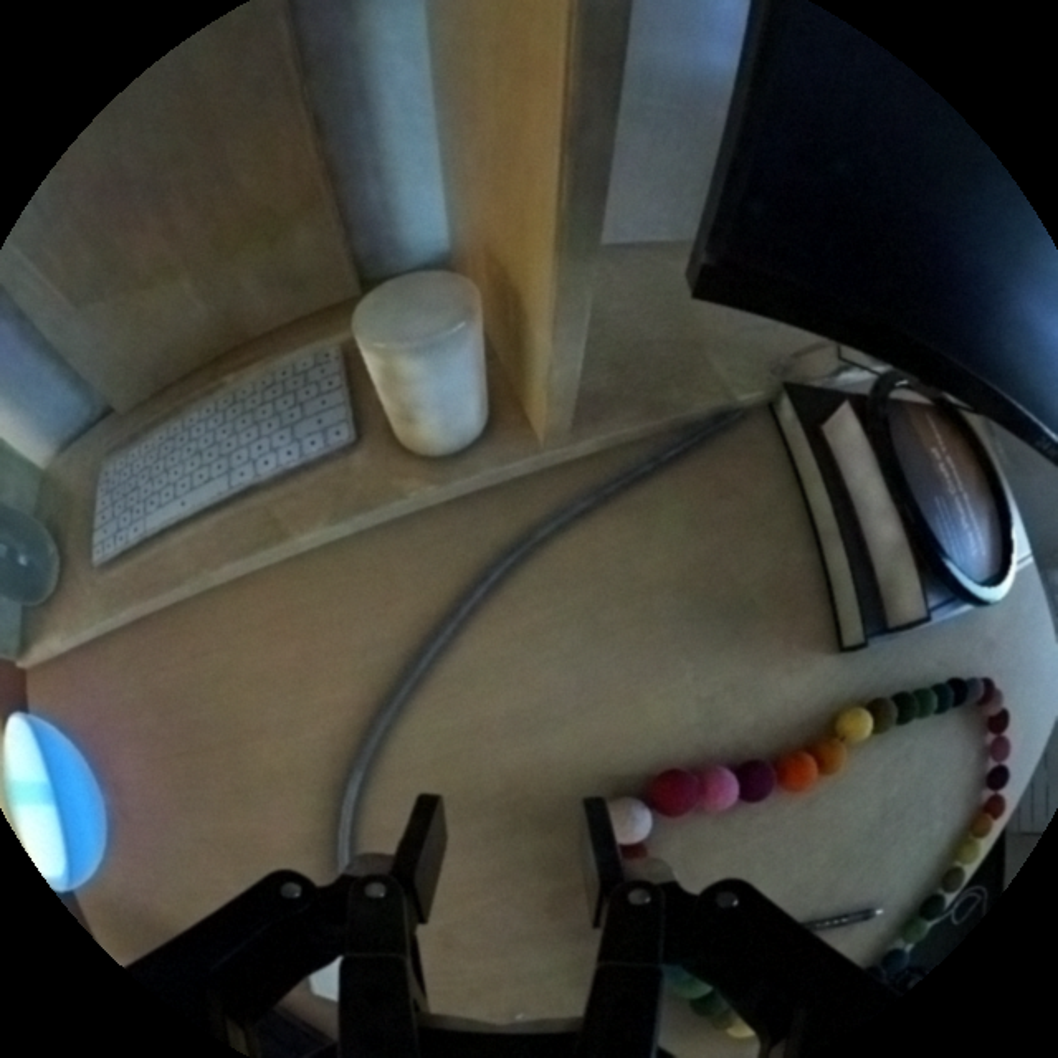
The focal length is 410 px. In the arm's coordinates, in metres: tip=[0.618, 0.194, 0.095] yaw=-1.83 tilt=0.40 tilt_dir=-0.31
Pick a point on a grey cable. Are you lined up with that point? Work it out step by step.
Grey cable: pixel (556, 523)
Spot straight below the gripper: (516, 762)
Error right in the image: about 0.023 m
Error up in the image: about 0.139 m
Image right, in the arm's axes = (cos(yaw), sin(yaw)) = (cos(-1.83), sin(-1.83)) = (-0.256, -0.967)
Image up, in the arm's axes = (-sin(yaw), cos(yaw)) = (0.967, -0.256)
Move = error right * image right + error up * image up = 0.023 * (-0.256, -0.967) + 0.139 * (0.967, -0.256) = (0.129, -0.058) m
Target = tip + move = (0.618, 0.194) + (0.129, -0.058) = (0.747, 0.136) m
Distance to move = sqrt(0.129^2 + (-0.058)^2) = 0.141 m
Lined up (within 0.02 m)? 0.141 >= 0.02, so no
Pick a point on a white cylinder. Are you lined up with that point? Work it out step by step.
White cylinder: pixel (428, 331)
Spot straight below the gripper: (516, 762)
Error right in the image: about -0.039 m
Error up in the image: about 0.185 m
Image right, in the arm's axes = (cos(yaw), sin(yaw)) = (cos(-1.83), sin(-1.83)) = (-0.256, -0.967)
Image up, in the arm's axes = (-sin(yaw), cos(yaw)) = (0.967, -0.256)
Move = error right * image right + error up * image up = -0.039 * (-0.256, -0.967) + 0.185 * (0.967, -0.256) = (0.189, -0.010) m
Target = tip + move = (0.618, 0.194) + (0.189, -0.010) = (0.807, 0.184) m
Distance to move = sqrt(0.189^2 + (-0.010)^2) = 0.189 m
Lined up (within 0.02 m)? 0.189 >= 0.02, so no
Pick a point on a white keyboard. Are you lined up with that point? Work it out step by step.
White keyboard: pixel (263, 445)
Spot straight below the gripper: (516, 762)
Error right in the image: about -0.180 m
Error up in the image: about 0.189 m
Image right, in the arm's axes = (cos(yaw), sin(yaw)) = (cos(-1.83), sin(-1.83)) = (-0.256, -0.967)
Image up, in the arm's axes = (-sin(yaw), cos(yaw)) = (0.967, -0.256)
Move = error right * image right + error up * image up = -0.180 * (-0.256, -0.967) + 0.189 * (0.967, -0.256) = (0.229, 0.126) m
Target = tip + move = (0.618, 0.194) + (0.229, 0.126) = (0.847, 0.320) m
Distance to move = sqrt(0.229^2 + 0.126^2) = 0.261 m
Lined up (within 0.02 m)? 0.261 >= 0.02, so no
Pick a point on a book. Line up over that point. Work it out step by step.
Book: pixel (805, 442)
Spot straight below the gripper: (516, 762)
Error right in the image: about 0.216 m
Error up in the image: about 0.199 m
Image right, in the arm's axes = (cos(yaw), sin(yaw)) = (cos(-1.83), sin(-1.83)) = (-0.256, -0.967)
Image up, in the arm's axes = (-sin(yaw), cos(yaw)) = (0.967, -0.256)
Move = error right * image right + error up * image up = 0.216 * (-0.256, -0.967) + 0.199 * (0.967, -0.256) = (0.137, -0.260) m
Target = tip + move = (0.618, 0.194) + (0.137, -0.260) = (0.755, -0.066) m
Distance to move = sqrt(0.137^2 + (-0.260)^2) = 0.294 m
Lined up already (within 0.02 m)? 0.294 >= 0.02, so no
